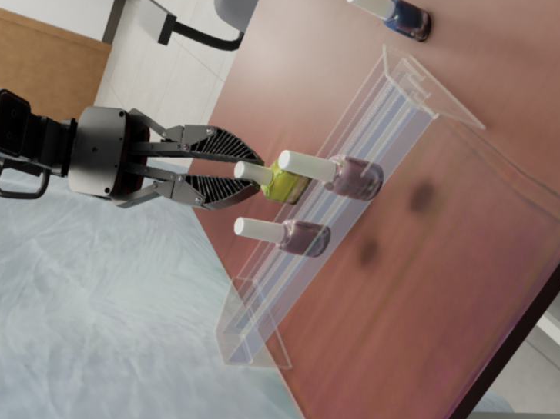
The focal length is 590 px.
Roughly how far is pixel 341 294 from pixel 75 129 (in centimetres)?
29.7

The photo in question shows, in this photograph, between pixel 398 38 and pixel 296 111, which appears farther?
pixel 296 111

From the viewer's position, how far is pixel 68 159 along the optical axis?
52.2 centimetres

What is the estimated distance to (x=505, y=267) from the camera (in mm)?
443

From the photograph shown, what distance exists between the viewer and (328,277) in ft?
1.991

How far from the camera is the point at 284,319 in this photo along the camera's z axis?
65.6cm

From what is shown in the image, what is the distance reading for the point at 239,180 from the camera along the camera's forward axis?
49.6 cm

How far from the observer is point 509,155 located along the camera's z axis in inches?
17.99

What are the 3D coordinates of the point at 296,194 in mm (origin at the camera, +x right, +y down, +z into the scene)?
(14, -14, 528)

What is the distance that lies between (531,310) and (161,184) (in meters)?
0.305

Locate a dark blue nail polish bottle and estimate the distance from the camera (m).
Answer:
(417, 22), 0.538 m

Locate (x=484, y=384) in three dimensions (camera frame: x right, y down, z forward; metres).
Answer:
(0.151, 0.131, 0.453)

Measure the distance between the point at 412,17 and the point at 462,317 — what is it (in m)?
0.266

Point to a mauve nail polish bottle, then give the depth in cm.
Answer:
[343,182], 46.2 cm

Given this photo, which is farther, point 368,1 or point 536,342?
point 536,342

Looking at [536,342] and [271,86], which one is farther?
[536,342]

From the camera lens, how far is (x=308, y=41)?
720 mm

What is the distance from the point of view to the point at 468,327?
459 mm

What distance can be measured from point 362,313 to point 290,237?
0.373 ft
